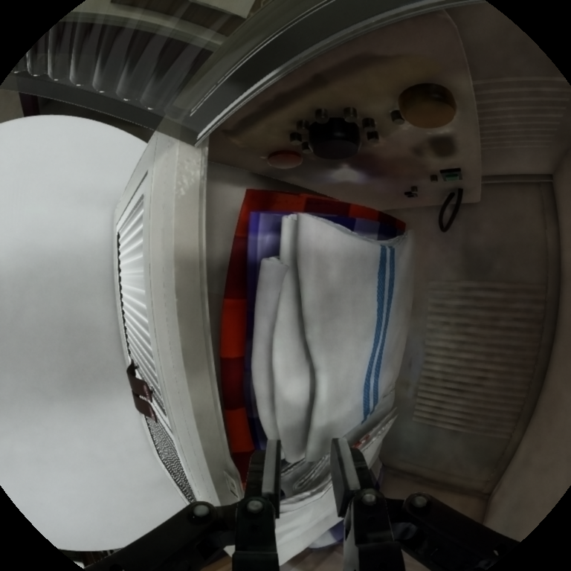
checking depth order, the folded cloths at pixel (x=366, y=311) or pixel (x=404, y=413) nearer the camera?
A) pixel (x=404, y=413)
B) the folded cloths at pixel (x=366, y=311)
B
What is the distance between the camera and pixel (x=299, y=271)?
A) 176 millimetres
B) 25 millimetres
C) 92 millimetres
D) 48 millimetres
C
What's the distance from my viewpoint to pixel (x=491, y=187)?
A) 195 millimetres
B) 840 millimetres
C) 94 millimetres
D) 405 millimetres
A
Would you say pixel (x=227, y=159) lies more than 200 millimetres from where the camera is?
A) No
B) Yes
A
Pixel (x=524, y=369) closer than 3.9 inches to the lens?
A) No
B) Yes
A
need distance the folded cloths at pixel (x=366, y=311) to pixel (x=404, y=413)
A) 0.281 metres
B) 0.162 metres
A
